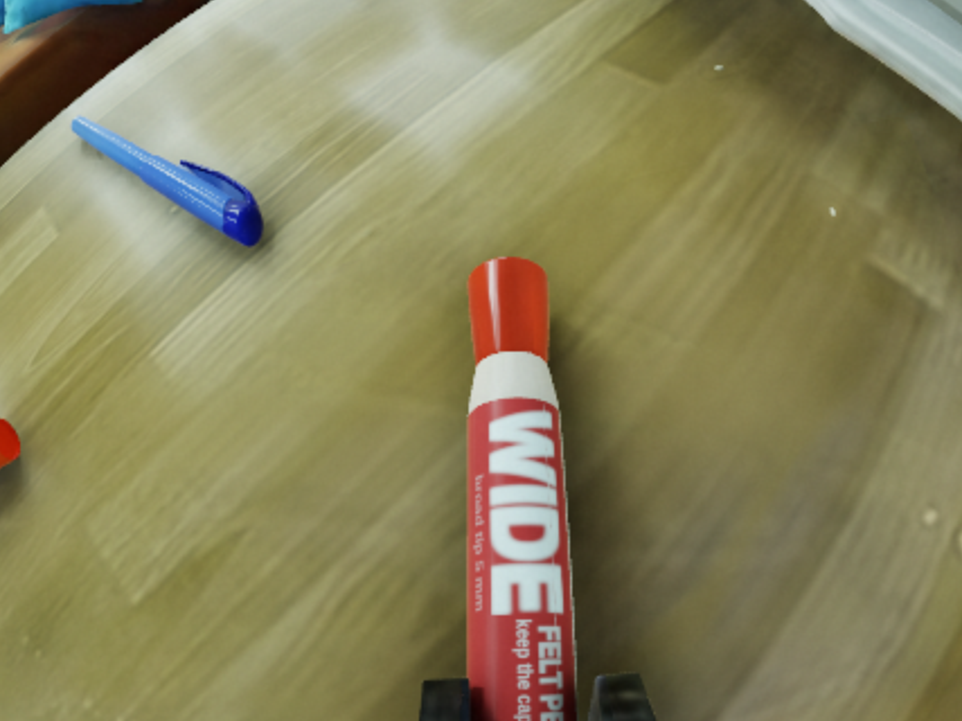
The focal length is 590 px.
> What is the depth gap between the gripper fingertips and the blue marker at 107,138, along the approach direction only? Round it.
Depth-wise, along the approach, the blue marker at 107,138 lies in front of the fingers by 13 cm.
> Compute the x-y correction (tool frame, no approach) needed to point the gripper at the blue marker at 107,138. Round it.
The in-plane displacement between the gripper axis and the blue marker at 107,138 amounts to 15 cm to the left and 11 cm up.
